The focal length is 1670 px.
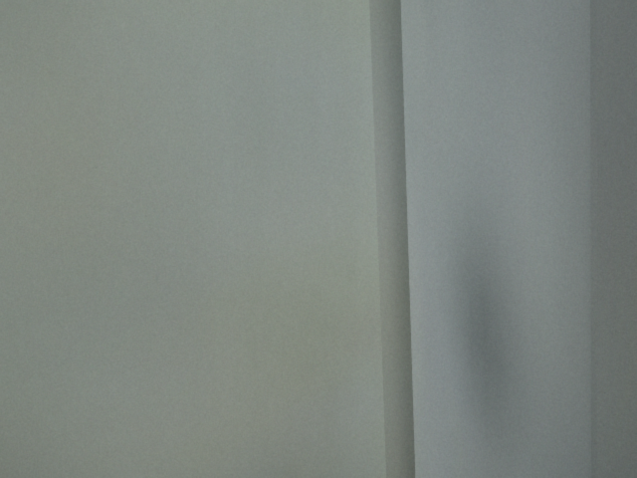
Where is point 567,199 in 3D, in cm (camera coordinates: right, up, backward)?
(25.3, 4.0, -169.2)

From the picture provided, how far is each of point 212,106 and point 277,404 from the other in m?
0.476

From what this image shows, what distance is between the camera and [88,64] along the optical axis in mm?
2372

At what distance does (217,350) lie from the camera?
8.261ft

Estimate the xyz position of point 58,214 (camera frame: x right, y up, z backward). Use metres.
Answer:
(-0.377, 0.035, -2.416)

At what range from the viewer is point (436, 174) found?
2.170m

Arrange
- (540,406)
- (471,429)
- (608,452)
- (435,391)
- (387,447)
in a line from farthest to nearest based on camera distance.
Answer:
1. (387,447)
2. (435,391)
3. (471,429)
4. (540,406)
5. (608,452)

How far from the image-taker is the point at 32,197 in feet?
7.880

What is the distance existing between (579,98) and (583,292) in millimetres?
196

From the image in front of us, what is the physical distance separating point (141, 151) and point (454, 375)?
58.2cm

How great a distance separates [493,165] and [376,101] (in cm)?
55.1

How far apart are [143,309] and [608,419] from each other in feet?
3.175

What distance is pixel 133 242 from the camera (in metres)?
2.450

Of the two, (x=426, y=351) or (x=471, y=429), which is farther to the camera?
(x=426, y=351)

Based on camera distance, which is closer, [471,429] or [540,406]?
[540,406]

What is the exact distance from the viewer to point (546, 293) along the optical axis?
1.783 meters

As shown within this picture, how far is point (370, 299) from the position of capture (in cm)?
255.1

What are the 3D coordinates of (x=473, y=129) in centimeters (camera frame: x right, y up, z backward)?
(18.4, 13.0, -199.0)

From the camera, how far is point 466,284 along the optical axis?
2083 millimetres

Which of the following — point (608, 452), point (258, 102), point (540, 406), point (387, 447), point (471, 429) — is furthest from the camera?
point (387, 447)

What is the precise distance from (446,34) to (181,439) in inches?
32.31

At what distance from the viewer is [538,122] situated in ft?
5.761

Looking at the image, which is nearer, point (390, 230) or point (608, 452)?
point (608, 452)
